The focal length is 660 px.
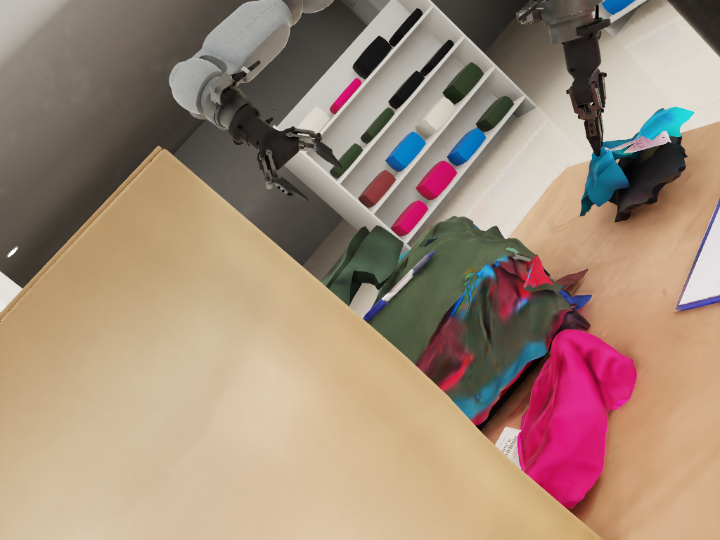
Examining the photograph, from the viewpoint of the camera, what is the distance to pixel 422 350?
938 mm

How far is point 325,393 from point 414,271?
51.2 centimetres

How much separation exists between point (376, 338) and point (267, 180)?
616 millimetres

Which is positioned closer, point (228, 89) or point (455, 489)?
point (455, 489)

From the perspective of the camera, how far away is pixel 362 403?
0.533m

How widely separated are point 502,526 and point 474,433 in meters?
0.083

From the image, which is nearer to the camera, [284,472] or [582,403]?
[284,472]

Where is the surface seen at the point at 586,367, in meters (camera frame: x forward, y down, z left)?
(0.781, 0.115, -0.268)

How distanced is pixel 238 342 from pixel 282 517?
0.139 metres

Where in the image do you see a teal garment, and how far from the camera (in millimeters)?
(608, 169), 986 millimeters

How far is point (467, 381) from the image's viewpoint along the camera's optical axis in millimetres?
930

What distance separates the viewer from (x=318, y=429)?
52.1 centimetres

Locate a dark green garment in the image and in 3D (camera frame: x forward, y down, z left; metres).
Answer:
[370,264], at (1.073, -0.010, -0.018)

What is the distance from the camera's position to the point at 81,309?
0.481 meters

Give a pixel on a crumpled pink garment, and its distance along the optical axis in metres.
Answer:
(587,372), 0.778 metres

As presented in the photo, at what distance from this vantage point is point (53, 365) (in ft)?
1.553

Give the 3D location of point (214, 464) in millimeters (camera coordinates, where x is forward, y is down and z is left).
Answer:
(497, 146, 110)

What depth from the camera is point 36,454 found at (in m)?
0.467

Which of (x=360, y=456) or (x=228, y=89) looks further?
(x=228, y=89)

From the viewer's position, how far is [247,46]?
1.203 metres
